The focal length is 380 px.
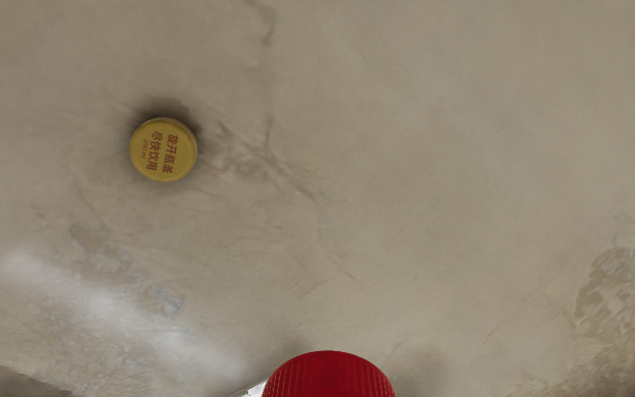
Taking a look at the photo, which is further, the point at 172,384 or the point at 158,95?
the point at 172,384

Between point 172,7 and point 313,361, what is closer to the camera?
point 313,361

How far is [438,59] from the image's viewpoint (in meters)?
0.211

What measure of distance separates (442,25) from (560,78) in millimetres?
86

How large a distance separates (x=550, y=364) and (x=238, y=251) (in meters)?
0.276

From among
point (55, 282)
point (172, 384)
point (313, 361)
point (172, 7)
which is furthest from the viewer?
point (172, 384)

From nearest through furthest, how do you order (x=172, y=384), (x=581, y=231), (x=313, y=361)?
1. (x=313, y=361)
2. (x=172, y=384)
3. (x=581, y=231)

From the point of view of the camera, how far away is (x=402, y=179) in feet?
0.746

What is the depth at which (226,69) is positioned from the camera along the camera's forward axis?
18.6cm

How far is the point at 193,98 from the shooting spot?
7.34 inches

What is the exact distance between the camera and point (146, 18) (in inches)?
6.78

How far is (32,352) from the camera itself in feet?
0.670

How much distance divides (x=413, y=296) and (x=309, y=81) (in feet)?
0.511

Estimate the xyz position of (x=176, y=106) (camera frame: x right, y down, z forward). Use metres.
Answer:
(-0.069, -0.045, 0.186)

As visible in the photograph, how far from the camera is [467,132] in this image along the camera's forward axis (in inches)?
9.00

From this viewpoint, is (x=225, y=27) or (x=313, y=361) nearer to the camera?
(x=313, y=361)

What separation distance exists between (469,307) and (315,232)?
13.3 cm

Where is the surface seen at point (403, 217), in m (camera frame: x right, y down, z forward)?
(0.053, 0.012, 0.235)

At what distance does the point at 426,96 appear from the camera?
216 mm

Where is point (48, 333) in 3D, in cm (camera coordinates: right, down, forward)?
(-14.8, 7.4, 20.3)

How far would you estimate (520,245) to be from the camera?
26.5 cm

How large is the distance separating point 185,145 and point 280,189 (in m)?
0.056
